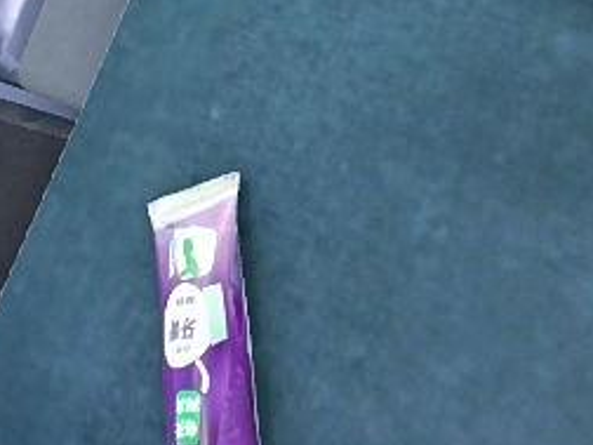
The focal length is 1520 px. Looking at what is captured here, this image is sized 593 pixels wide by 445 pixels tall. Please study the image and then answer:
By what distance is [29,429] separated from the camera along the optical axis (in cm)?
72.6

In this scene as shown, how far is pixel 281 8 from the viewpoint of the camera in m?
0.687

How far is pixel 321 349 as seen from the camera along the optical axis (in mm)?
648

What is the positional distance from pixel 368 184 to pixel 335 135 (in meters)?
0.029

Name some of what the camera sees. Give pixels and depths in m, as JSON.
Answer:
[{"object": "purple toothpaste tube", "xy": [203, 410], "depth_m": 0.638}]

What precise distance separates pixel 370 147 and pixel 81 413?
18.3 cm

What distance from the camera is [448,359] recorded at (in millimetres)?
615

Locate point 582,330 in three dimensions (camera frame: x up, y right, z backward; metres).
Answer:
(-0.042, 0.110, -0.585)

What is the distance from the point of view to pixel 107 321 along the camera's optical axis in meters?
0.712

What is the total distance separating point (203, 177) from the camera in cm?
69.6

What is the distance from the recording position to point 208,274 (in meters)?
0.662

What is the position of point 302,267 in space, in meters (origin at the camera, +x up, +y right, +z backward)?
(-0.019, 0.003, -0.660)

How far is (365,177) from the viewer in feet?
2.131
